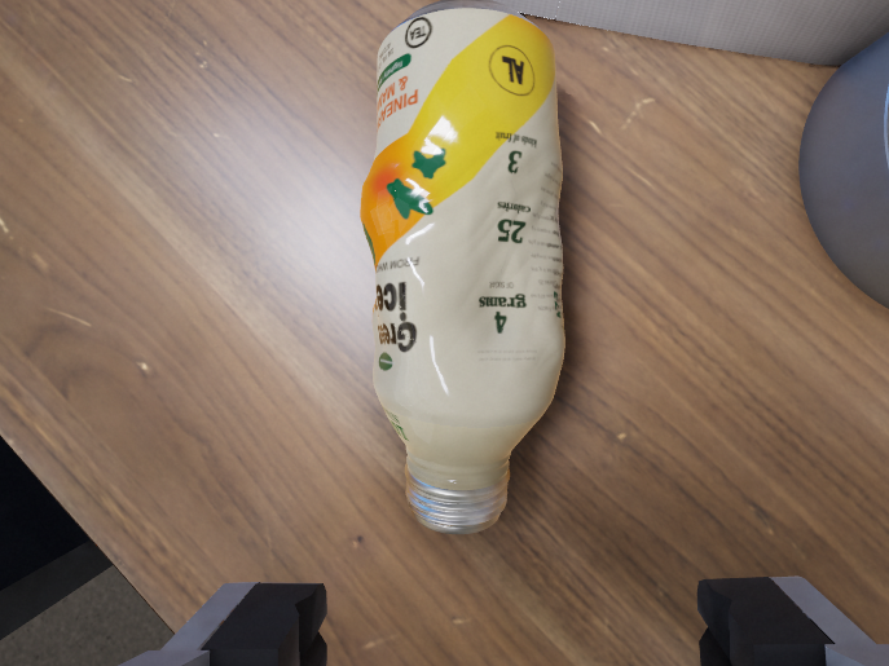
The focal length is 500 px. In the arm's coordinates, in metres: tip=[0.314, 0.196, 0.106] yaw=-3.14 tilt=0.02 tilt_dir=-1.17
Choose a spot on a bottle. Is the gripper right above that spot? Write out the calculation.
Bottle: at (474, 215)
Spot straight below the gripper: (506, 451)
Gap right in the image ~ -0.009 m
Gap up in the image ~ 0.077 m
Image right, in the arm's axes = (cos(yaw), sin(yaw)) = (cos(-3.14), sin(-3.14)) = (-1.000, -0.002)
Image up, in the arm's axes = (-sin(yaw), cos(yaw)) = (0.002, -1.000)
Move = gap right * image right + gap up * image up = -0.009 * (-1.000, -0.002) + 0.077 * (0.002, -1.000) = (0.009, -0.077) m
Target = tip + move = (0.314, 0.196) + (0.009, -0.077) = (0.323, 0.119) m
Length of the move = sqrt(0.009**2 + (-0.077)**2) = 0.078 m
Lined up (within 0.02 m)? 0.078 >= 0.02, so no
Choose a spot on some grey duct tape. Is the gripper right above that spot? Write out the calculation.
Grey duct tape: at (857, 184)
Spot straight below the gripper: (506, 451)
Gap right in the image ~ 0.129 m
Gap up in the image ~ 0.091 m
Image right, in the arm's axes = (cos(yaw), sin(yaw)) = (cos(-3.14), sin(-3.14)) = (-1.000, -0.002)
Image up, in the arm's axes = (-sin(yaw), cos(yaw)) = (0.002, -1.000)
Move = gap right * image right + gap up * image up = 0.129 * (-1.000, -0.002) + 0.091 * (0.002, -1.000) = (-0.129, -0.091) m
Target = tip + move = (0.314, 0.196) + (-0.129, -0.091) = (0.185, 0.105) m
Length of the move = sqrt((-0.129)**2 + (-0.091)**2) = 0.158 m
Lined up (within 0.02 m)? 0.158 >= 0.02, so no
